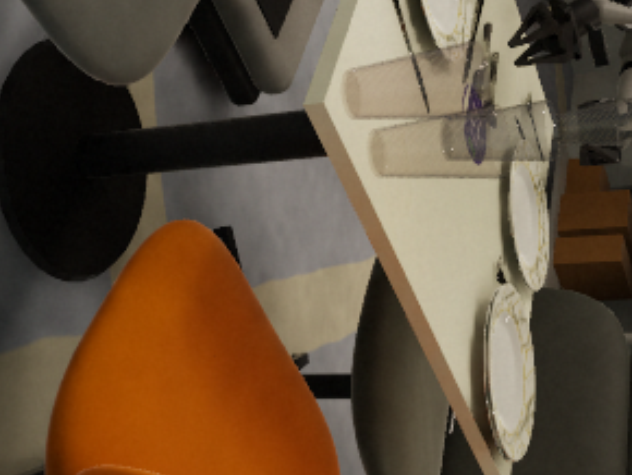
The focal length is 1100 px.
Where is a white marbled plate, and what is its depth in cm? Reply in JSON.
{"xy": [515, 395], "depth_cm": 167.4}
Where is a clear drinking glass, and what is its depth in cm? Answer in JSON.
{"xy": [397, 155], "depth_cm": 123.9}
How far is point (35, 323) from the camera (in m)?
1.83
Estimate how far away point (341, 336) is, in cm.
295.4
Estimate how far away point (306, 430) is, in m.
1.56
